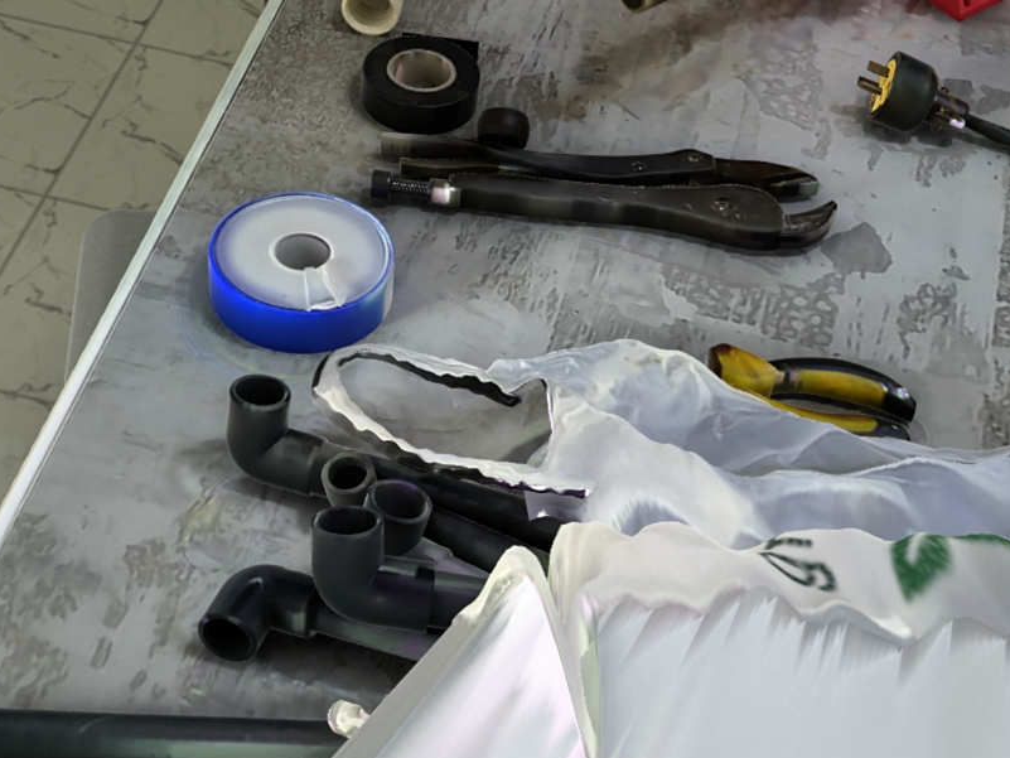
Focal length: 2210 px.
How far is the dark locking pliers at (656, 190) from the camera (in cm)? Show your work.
Physical span ≈ 22.9 cm
Opposite edges: (381, 153), (835, 215)
Span in pixels = sqrt((835 - 381)^2 + (215 - 153)^2) = 458 px
Depth = focal length * physical span / span in pixels = 2210 * 22.9 / 458 = 110.5 cm
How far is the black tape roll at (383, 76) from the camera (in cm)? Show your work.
Physical span ≈ 6.0 cm
Opposite edges: (362, 77), (478, 90)
Span in pixels = sqrt((478 - 362)^2 + (90 - 77)^2) = 117 px
Depth = focal length * physical span / span in pixels = 2210 * 6.0 / 117 = 113.3 cm
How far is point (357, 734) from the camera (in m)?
0.78
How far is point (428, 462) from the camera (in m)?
0.90
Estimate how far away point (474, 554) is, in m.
0.91
